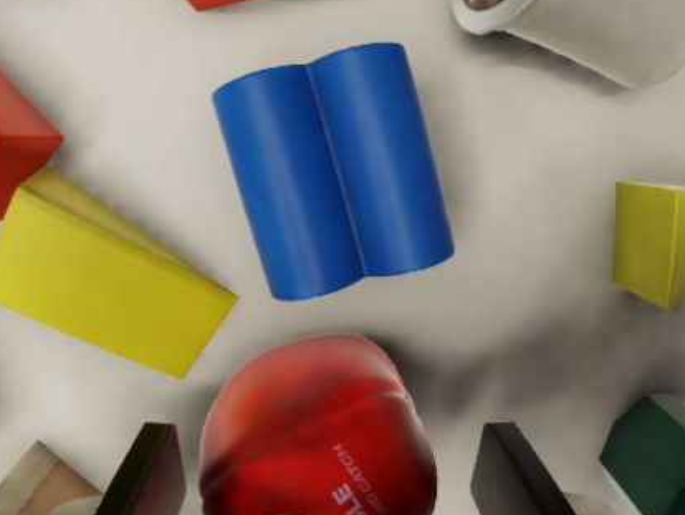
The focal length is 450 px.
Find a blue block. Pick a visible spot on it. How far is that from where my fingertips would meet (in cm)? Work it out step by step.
Where the fingertips would meet: pixel (329, 441), depth: about 10.9 cm
Blue block: pixel (313, 194), depth: about 7.1 cm
Ahead = object depth - fingertip depth = 7.1 - 10.9 = -3.8 cm
Right of the fingertips: about -0.4 cm
Down from the fingertips: about -5.0 cm
Straight-line distance = sqrt(ahead^2 + right^2 + down^2) = sqrt((-3.8)^2 + (-0.4)^2 + (-5.0)^2) = 6.3 cm
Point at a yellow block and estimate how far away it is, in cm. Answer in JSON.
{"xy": [45, 274], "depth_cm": 9.2}
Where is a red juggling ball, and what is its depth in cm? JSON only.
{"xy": [343, 419], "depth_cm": 7.9}
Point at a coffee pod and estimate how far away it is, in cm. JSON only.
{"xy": [596, 19], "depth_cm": 6.0}
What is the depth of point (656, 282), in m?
0.09
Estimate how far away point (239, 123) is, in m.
0.07
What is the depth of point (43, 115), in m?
0.10
